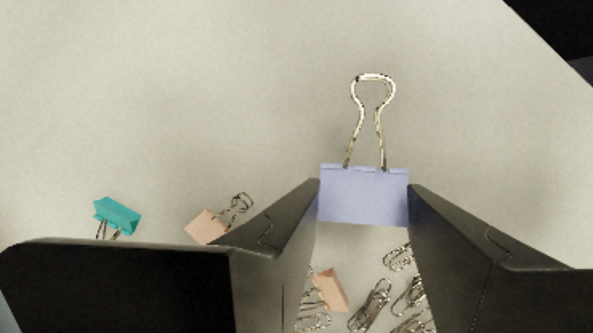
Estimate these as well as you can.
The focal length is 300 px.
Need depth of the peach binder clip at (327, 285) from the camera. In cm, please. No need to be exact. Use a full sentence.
The camera sees the peach binder clip at (327, 285) at a depth of 15cm.
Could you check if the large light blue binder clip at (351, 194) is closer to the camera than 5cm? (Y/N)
N.
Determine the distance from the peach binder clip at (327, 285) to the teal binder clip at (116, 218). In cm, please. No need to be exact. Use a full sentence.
As the crow flies, the peach binder clip at (327, 285) to the teal binder clip at (116, 218) is 11cm.
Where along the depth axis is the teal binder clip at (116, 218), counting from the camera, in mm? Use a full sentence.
The camera is separated from the teal binder clip at (116, 218) by 162mm.
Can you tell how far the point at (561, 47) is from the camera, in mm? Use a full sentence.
The camera sees the point at (561, 47) at a depth of 698mm.
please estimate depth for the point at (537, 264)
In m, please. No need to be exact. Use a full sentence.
The estimated depth of the point at (537, 264) from the camera is 0.05m.
